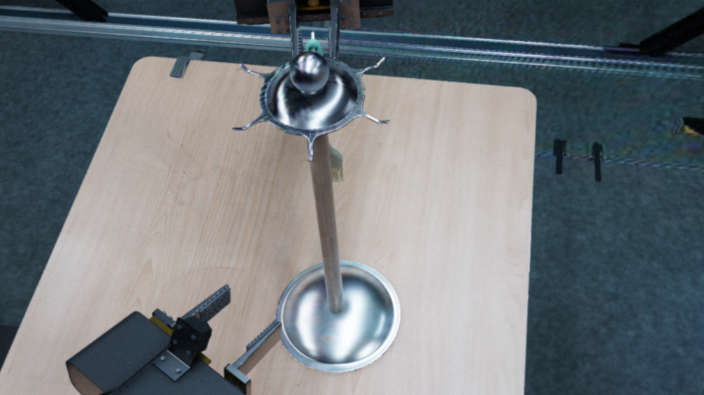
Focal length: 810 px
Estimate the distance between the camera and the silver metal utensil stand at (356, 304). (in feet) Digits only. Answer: 3.1
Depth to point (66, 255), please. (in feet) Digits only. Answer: 3.4
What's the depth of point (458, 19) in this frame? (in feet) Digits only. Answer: 7.0
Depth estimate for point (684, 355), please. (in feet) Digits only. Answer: 5.1
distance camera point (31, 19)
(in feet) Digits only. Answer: 7.1
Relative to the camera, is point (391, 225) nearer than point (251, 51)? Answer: yep
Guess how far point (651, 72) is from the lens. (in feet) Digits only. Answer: 6.4
